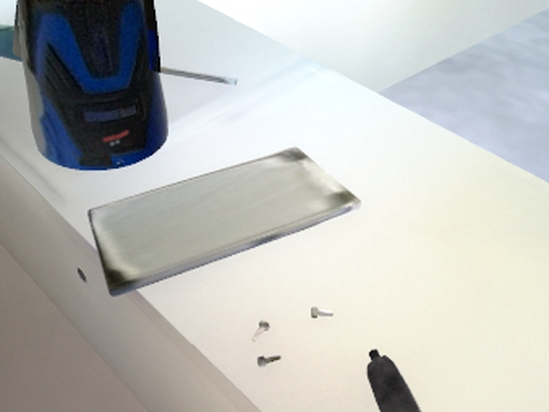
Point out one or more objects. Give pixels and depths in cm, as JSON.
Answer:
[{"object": "black elongated pod", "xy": [386, 375], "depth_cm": 29.0}, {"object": "blue rounded cylinder", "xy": [104, 20], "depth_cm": 37.2}, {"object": "grey rectangular slab", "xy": [208, 226], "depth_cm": 37.7}]

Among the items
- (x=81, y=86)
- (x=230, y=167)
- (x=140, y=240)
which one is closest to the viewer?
(x=140, y=240)

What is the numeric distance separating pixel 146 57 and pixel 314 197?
5.91 inches

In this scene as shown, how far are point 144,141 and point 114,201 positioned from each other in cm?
6.2

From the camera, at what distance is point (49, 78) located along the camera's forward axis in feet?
1.276

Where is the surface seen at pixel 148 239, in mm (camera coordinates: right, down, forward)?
(-77, 20, 366)

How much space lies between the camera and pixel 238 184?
411 millimetres

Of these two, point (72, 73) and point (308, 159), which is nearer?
point (72, 73)

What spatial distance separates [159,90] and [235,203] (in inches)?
4.32

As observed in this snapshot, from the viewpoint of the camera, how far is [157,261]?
1.156ft

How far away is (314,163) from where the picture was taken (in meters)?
0.434

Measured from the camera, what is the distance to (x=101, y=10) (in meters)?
0.369

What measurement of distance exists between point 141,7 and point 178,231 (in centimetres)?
15.3

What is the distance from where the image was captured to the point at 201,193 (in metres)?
0.401

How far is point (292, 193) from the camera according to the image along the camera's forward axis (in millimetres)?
405

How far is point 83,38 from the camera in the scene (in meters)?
0.372

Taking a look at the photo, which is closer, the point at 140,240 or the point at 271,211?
the point at 140,240

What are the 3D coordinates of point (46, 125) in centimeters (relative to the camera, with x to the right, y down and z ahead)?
(-15.7, -5.5, 41.5)
